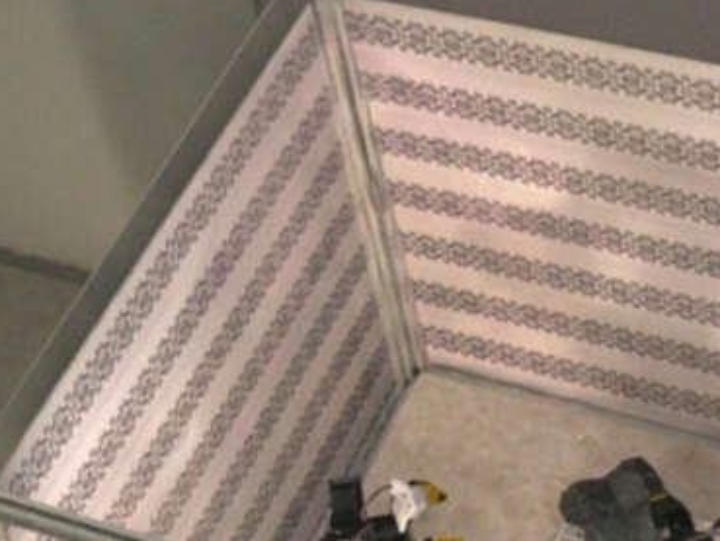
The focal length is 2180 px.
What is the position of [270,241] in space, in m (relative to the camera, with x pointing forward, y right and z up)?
(3.518, -0.144, 0.047)

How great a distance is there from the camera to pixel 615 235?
11.887 feet

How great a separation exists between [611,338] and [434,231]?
1.212 ft

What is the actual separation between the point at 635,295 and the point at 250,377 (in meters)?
0.681

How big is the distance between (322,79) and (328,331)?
0.502 meters

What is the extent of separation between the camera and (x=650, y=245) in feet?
11.820

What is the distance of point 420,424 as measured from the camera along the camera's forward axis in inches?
159.10

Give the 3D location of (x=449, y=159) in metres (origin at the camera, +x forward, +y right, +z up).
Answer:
(3.653, 0.151, 0.186)

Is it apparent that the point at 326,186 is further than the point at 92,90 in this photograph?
No

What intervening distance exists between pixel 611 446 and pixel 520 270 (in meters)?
0.386

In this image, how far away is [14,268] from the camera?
14.666 ft

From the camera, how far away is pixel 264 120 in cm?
339.5

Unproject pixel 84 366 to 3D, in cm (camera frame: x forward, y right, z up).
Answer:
(306.9, -38.5, -13.4)

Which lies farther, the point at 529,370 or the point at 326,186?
the point at 529,370

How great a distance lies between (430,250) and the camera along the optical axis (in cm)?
387.8

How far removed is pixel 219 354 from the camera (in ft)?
11.317

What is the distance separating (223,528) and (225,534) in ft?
0.055

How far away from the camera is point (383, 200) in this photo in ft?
12.378

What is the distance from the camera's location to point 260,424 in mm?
3659

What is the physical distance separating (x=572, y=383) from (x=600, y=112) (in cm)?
75.6
